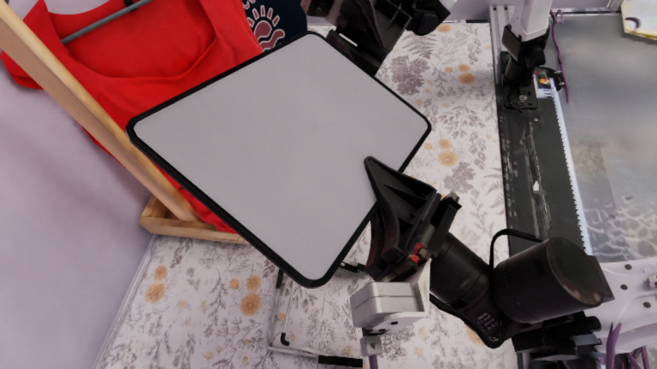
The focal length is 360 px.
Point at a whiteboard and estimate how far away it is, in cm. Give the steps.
Pixel: (257, 119)
Endpoints: (214, 76), (375, 211)
Apparent size = √((375 - 214)² + (211 - 76)²) = 210 px
True size ≈ 21.3 cm
Distance = focal length × true size / apparent size = 360 × 21.3 / 210 = 36.5 cm
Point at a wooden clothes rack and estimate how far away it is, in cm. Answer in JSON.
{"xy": [163, 214], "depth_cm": 80.5}
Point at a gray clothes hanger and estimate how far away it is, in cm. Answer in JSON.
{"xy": [112, 17], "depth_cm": 52.8}
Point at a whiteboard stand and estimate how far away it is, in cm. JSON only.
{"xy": [346, 361], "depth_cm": 58.5}
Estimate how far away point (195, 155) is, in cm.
30.7
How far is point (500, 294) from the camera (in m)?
0.307
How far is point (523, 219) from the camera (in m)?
0.693
